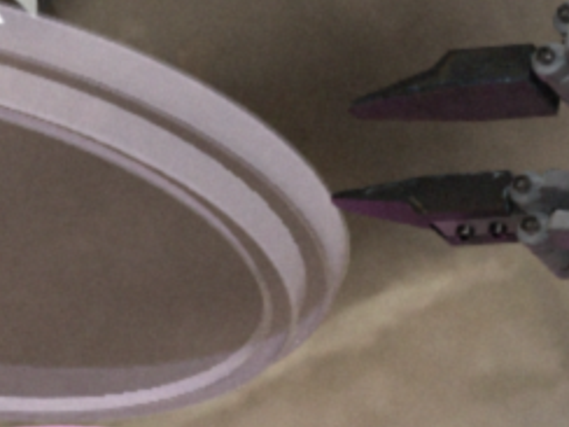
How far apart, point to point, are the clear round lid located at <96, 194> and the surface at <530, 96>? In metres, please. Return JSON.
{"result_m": 0.13}
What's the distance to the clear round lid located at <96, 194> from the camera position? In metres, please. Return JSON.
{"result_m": 1.56}
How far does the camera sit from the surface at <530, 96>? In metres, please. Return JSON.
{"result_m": 1.52}
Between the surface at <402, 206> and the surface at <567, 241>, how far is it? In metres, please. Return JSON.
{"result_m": 0.06}
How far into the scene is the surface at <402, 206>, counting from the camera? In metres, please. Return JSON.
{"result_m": 1.52}
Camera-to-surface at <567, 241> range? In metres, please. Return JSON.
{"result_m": 1.49}
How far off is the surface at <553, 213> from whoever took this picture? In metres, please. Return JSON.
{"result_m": 1.48}
